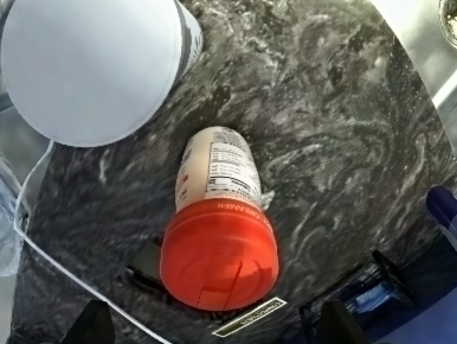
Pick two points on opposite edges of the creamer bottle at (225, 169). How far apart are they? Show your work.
True size ≈ 6.4 cm
Edge pixels: (179, 171), (256, 169)
Apparent size = √((256 − 179)² + (171 − 169)²) = 77 px
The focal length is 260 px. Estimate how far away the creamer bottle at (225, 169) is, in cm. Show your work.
Depth = focal length × true size ÷ apparent size = 260 × 6.4 ÷ 77 = 21.6 cm
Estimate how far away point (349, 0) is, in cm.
18.7
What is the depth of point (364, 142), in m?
0.28
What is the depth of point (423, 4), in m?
0.27
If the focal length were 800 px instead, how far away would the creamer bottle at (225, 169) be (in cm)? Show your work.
Depth = focal length × true size ÷ apparent size = 800 × 6.4 ÷ 77 = 66.5 cm
